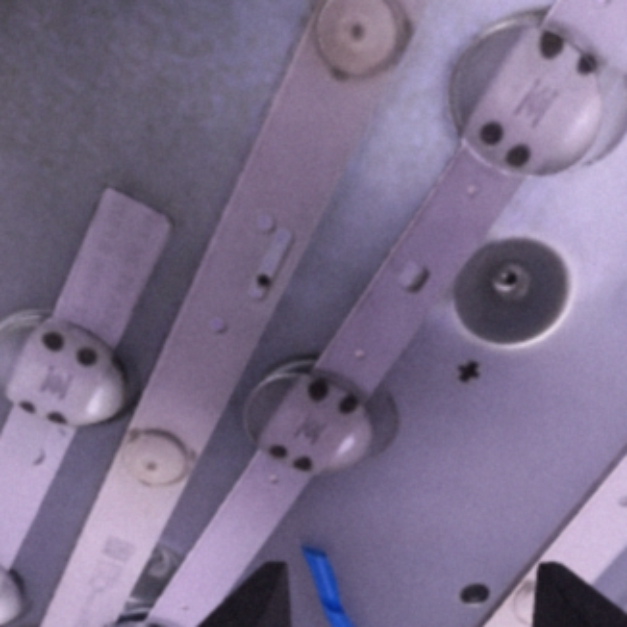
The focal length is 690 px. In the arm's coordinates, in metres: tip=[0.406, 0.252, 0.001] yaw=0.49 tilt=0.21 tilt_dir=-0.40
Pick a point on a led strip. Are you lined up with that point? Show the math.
Led strip: pixel (551, 87)
Where the gripper would land: (361, 348)
Offset right in the image ≈ 0.035 m
Offset up in the image ≈ 0.054 m
Image right, in the arm's axes = (cos(yaw), sin(yaw)) = (cos(0.49), sin(0.49)) = (0.882, 0.471)
Image up, in the arm's axes = (-sin(yaw), cos(yaw)) = (-0.471, 0.882)
Move = offset right · image right + offset up · image up = 0.035 · (0.882, 0.471) + 0.054 · (-0.471, 0.882) = (0.005, 0.064) m
Goal = tip + move = (0.406, 0.252) + (0.005, 0.064) = (0.411, 0.316) m
Length of the move = √(0.005² + 0.064²) = 0.064 m
Lined up (within 0.02 m)? 0.064 ≥ 0.02, so no
